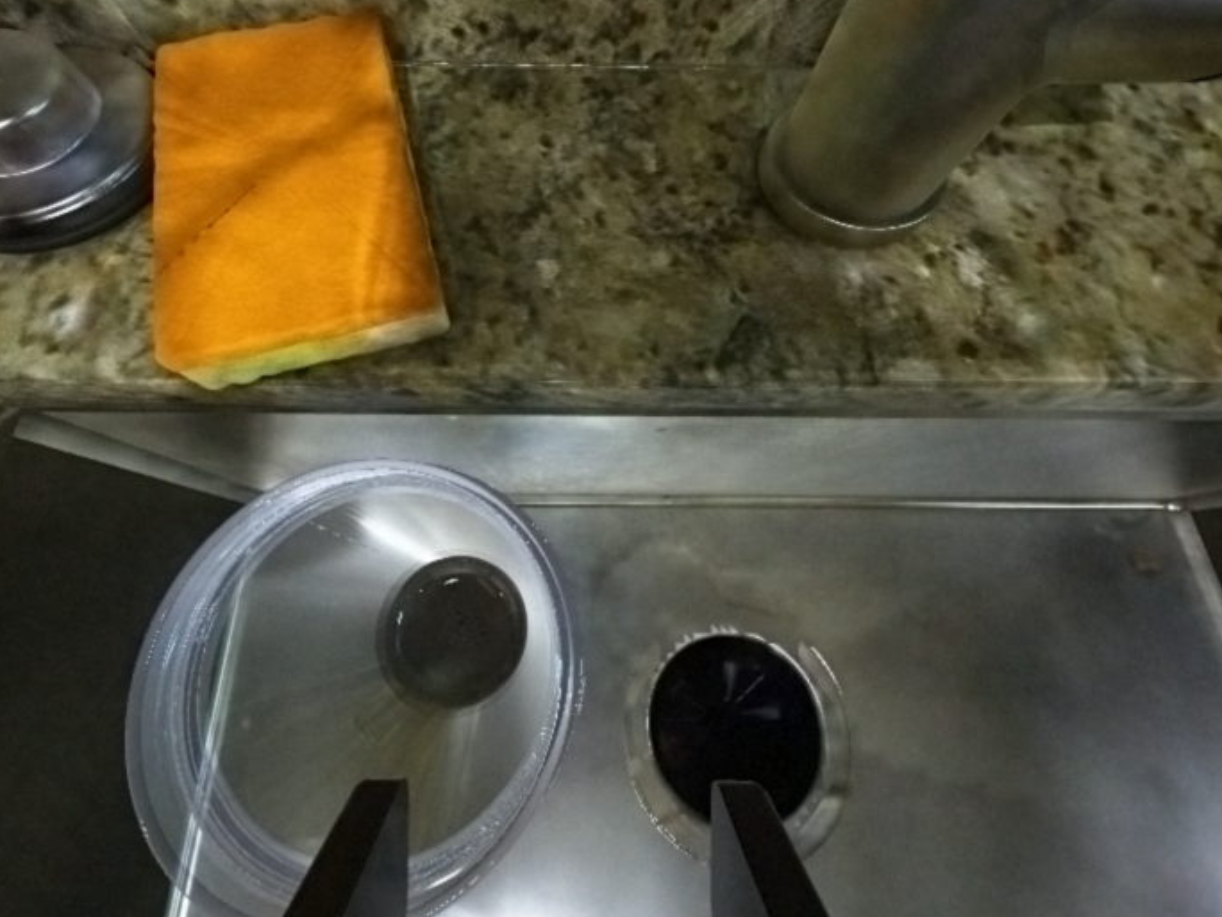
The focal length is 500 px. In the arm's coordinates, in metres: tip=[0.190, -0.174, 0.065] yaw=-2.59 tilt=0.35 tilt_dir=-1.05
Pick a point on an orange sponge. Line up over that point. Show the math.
Orange sponge: at (283, 193)
Spot straight below the gripper: (559, 755)
Gap right in the image ≈ -0.077 m
Gap up in the image ≈ 0.135 m
Image right, in the arm's axes = (cos(yaw), sin(yaw)) = (cos(-2.59), sin(-2.59)) = (-0.852, -0.524)
Image up, in the arm's axes = (-sin(yaw), cos(yaw)) = (0.524, -0.852)
Move = gap right · image right + gap up · image up = -0.077 · (-0.852, -0.524) + 0.135 · (0.524, -0.852) = (0.136, -0.075) m
Target = tip + move = (0.190, -0.174) + (0.136, -0.075) = (0.326, -0.249) m
Length of the move = √(0.136² + (-0.075)²) = 0.155 m
Lined up before moving (within 0.02 m)? 0.155 ≥ 0.02, so no
